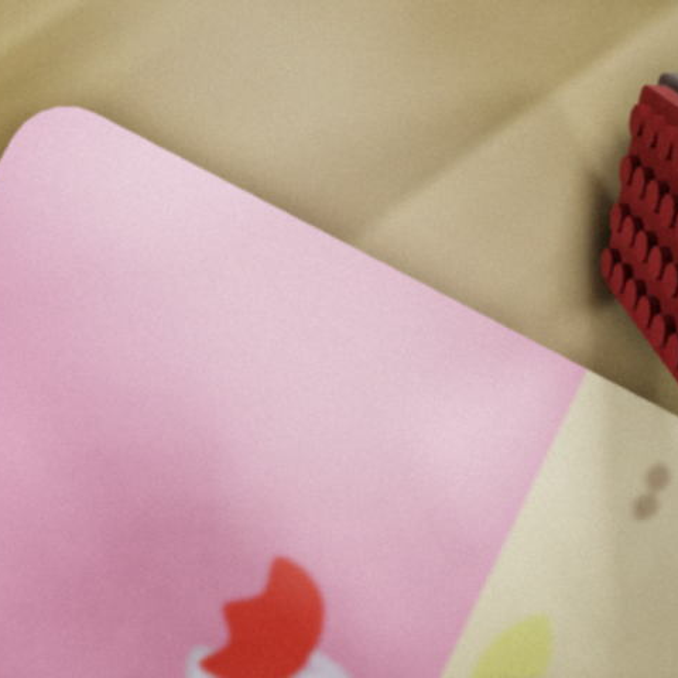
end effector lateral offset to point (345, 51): Right by 0.4 in.
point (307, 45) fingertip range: 0.5 in.
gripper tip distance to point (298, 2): 0.7 in.
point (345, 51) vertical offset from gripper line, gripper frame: Up by 0.4 in.
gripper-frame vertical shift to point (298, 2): Up by 0.6 in.
